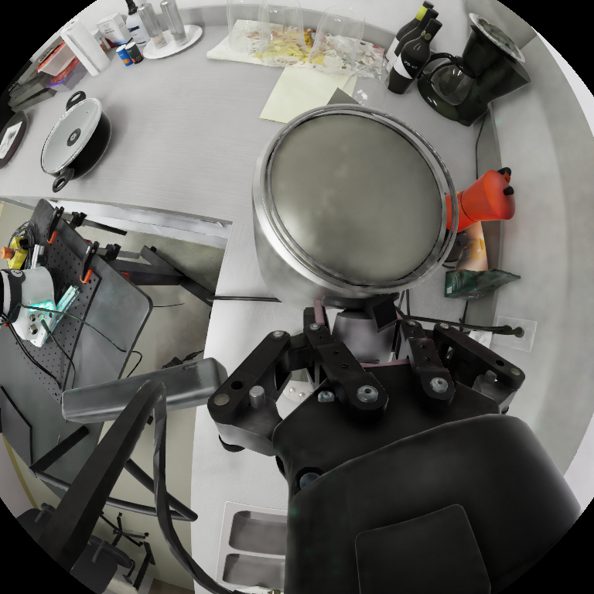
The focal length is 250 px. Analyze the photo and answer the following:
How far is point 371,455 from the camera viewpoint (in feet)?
0.127

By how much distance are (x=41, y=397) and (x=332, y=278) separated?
100.3 cm

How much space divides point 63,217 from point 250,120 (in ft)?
1.922

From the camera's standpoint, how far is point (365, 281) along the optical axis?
0.384 feet

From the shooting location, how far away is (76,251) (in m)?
0.460

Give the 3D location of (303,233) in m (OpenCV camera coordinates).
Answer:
(0.003, -0.029, 0.113)

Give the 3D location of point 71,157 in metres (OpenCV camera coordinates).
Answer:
(-0.560, -0.346, 0.357)

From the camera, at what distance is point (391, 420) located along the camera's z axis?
0.068 meters

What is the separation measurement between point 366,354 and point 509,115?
0.863 metres

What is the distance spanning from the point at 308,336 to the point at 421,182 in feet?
0.346

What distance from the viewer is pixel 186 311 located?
1403 millimetres

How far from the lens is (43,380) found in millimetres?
447

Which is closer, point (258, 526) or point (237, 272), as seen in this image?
point (237, 272)

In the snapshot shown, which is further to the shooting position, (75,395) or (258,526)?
(258,526)

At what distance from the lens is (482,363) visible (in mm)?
86

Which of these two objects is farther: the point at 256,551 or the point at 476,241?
the point at 256,551

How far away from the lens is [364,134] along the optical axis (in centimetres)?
11.4

